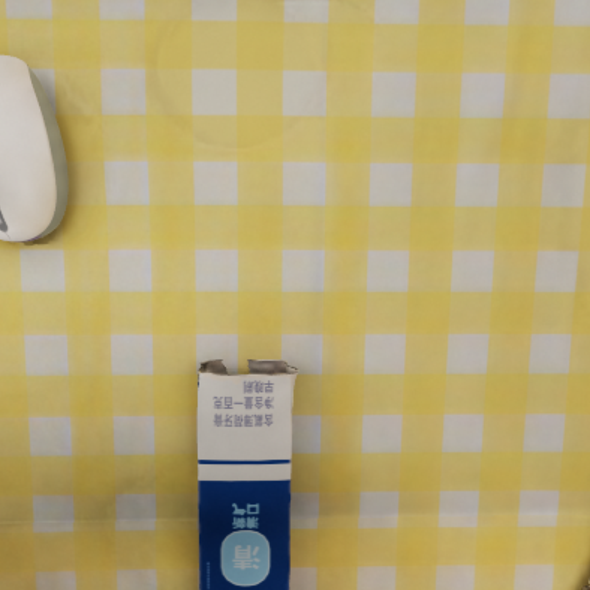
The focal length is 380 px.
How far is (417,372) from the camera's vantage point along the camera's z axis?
0.849 ft

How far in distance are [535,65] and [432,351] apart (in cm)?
18.9

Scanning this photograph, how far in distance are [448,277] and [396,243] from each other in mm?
42

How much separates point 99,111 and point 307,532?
1.003 ft

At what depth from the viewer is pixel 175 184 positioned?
0.24 metres

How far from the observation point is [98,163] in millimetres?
230

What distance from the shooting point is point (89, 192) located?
228mm

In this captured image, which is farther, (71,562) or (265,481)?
(71,562)

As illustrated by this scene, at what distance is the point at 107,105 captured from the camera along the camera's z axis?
9.09 inches

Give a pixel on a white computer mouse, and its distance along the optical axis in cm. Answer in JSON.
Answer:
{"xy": [0, 128], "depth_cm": 19.1}

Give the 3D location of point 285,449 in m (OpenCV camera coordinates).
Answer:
(-0.009, 0.089, 0.203)

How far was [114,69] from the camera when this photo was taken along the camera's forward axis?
9.13 inches

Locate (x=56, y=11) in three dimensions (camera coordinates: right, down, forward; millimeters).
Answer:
(-148, -168, 227)

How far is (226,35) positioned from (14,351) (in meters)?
0.24

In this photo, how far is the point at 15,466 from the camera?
218 mm

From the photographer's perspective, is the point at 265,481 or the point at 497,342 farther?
the point at 497,342

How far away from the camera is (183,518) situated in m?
0.23
